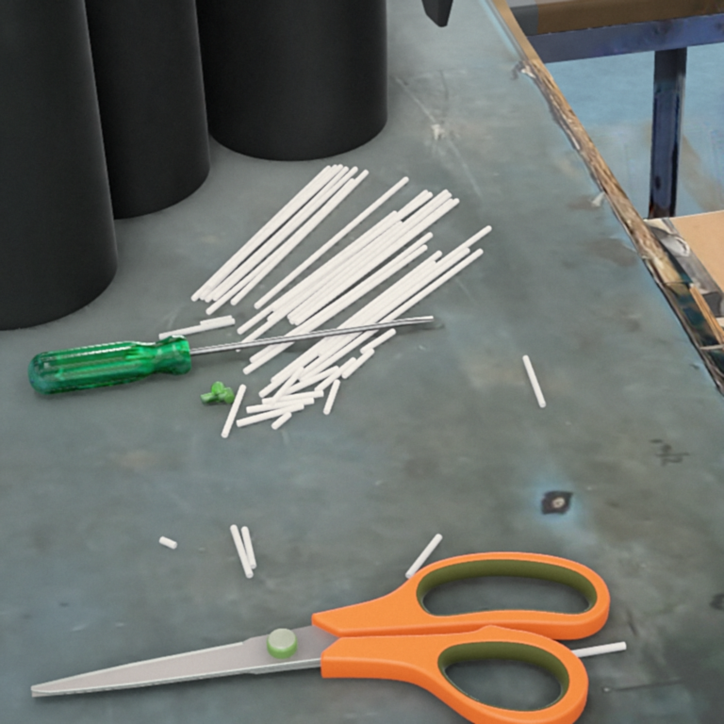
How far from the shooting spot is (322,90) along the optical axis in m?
0.821

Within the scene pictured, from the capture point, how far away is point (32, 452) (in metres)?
0.660

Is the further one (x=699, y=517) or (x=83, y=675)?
(x=699, y=517)

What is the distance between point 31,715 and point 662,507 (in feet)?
0.803

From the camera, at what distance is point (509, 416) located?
673mm

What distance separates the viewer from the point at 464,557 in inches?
23.26

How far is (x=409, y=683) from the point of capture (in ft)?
1.829

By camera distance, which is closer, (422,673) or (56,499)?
(422,673)

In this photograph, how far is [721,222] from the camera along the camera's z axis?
1271 mm

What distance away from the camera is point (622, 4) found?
155.9cm

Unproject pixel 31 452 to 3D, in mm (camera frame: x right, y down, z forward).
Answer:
(-132, 36, 660)

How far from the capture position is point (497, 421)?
67.0 cm

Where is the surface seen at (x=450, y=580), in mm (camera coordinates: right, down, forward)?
(31, 78, 590)

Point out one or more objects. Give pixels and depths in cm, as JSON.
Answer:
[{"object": "green screwdriver", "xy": [58, 366], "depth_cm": 68.0}, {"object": "white tube", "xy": [330, 176], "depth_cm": 82.4}, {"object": "orange scissors", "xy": [396, 617], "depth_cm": 56.8}]

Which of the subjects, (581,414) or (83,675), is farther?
(581,414)

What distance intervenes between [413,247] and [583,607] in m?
0.240

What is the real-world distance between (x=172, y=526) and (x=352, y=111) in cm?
29.3

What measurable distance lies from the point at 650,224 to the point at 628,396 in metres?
0.610
